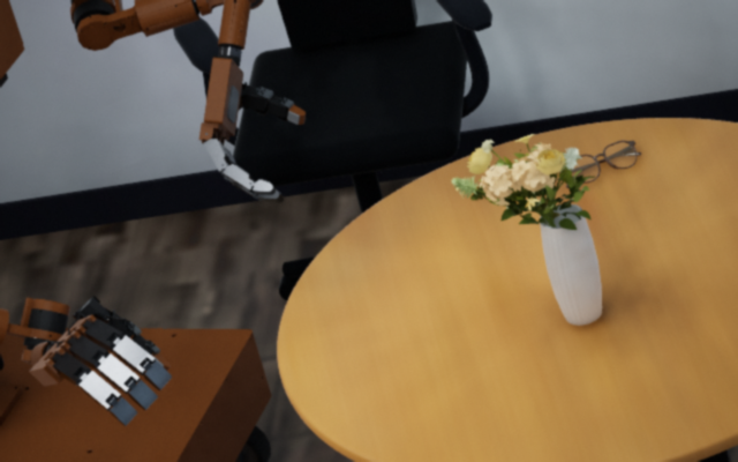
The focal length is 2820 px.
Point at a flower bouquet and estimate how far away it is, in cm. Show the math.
Pixel: (526, 184)
Edges: (519, 215), (528, 135)
Span in the image = √((528 − 519)² + (215 − 135)²) = 81 px
Real span ≈ 12.4 cm
Depth = focal length × real span / span in the image = 2820 × 12.4 / 81 = 431.7 cm
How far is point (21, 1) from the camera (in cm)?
623.6
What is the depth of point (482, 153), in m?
4.336
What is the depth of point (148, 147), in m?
6.416
